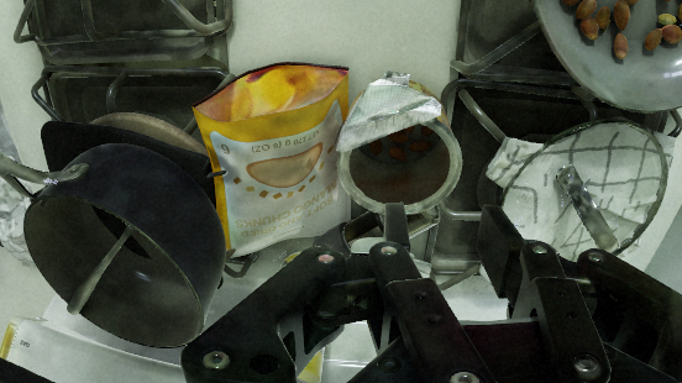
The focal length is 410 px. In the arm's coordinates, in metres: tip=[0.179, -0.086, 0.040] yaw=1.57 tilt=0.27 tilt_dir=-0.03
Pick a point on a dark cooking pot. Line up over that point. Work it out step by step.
Dark cooking pot: at (187, 251)
Spot straight below the gripper: (419, 115)
Gap right in the image ≈ -0.147 m
Gap up in the image ≈ -0.079 m
Image right, in the arm's axes = (cos(yaw), sin(yaw)) = (cos(1.57), sin(1.57)) = (0.001, 1.000)
Image up, in the arm's axes = (-sin(yaw), cos(yaw)) = (-1.000, 0.001)
Move = gap right · image right + gap up · image up = -0.147 · (0.001, 1.000) + (-0.079) · (-1.000, 0.001) = (0.079, -0.147) m
New position = tip + move = (0.179, -0.086) + (0.079, -0.147) = (0.258, -0.233) m
Distance to move = √(0.079² + (-0.147)²) = 0.167 m
Lined up to begin with (within 0.02 m)? 0.167 ≥ 0.02, so no
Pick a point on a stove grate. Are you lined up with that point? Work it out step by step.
Stove grate: at (517, 77)
Spot straight below the gripper: (419, 115)
Gap right in the image ≈ 0.082 m
Gap up in the image ≈ 0.011 m
Image right, in the arm's axes = (cos(yaw), sin(yaw)) = (cos(1.57), sin(1.57)) = (0.001, 1.000)
Image up, in the arm's axes = (-sin(yaw), cos(yaw)) = (-1.000, 0.001)
Move = gap right · image right + gap up · image up = 0.082 · (0.001, 1.000) + 0.011 · (-1.000, 0.001) = (-0.011, 0.082) m
New position = tip + move = (0.179, -0.086) + (-0.011, 0.082) = (0.168, -0.004) m
Distance to move = √((-0.011)² + 0.082²) = 0.083 m
Lined up (within 0.02 m)? 0.083 ≥ 0.02, so no
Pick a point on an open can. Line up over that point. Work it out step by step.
Open can: at (377, 180)
Spot straight below the gripper: (419, 115)
Gap right in the image ≈ -0.022 m
Gap up in the image ≈ -0.077 m
Image right, in the arm's axes = (cos(yaw), sin(yaw)) = (cos(1.57), sin(1.57)) = (0.001, 1.000)
Image up, in the arm's axes = (-sin(yaw), cos(yaw)) = (-1.000, 0.001)
Move = gap right · image right + gap up · image up = -0.022 · (0.001, 1.000) + (-0.077) · (-1.000, 0.001) = (0.077, -0.022) m
New position = tip + move = (0.179, -0.086) + (0.077, -0.022) = (0.256, -0.108) m
Distance to move = √(0.077² + (-0.022)²) = 0.080 m
Lined up to begin with (within 0.02 m)? 0.080 ≥ 0.02, so no
